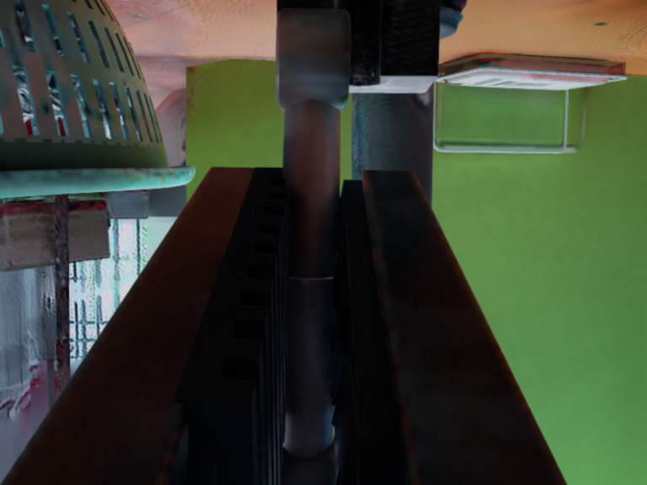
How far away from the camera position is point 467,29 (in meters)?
0.399

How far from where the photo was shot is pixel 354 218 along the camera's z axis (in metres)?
0.059

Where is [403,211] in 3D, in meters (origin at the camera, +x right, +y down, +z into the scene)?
(0.007, -0.003, 0.058)

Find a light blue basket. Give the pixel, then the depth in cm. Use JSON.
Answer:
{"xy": [39, 163], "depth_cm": 19.4}

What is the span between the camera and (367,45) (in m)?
0.112

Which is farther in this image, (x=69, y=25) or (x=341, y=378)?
(x=69, y=25)

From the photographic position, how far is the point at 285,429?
0.066 m

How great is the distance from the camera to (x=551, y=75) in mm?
503

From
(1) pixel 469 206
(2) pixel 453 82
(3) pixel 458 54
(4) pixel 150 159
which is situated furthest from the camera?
(1) pixel 469 206

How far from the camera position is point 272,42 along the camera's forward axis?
17.73 inches

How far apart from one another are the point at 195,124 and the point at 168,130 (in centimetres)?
22.5

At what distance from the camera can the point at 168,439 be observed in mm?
31

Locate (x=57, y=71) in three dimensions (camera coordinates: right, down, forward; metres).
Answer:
(-0.085, -0.055, 0.205)

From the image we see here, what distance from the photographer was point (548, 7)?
0.339 metres

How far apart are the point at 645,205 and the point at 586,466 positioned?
27.3 centimetres

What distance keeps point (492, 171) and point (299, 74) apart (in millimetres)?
552

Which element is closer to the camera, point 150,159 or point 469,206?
point 150,159

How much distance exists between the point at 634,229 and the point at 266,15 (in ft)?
1.485
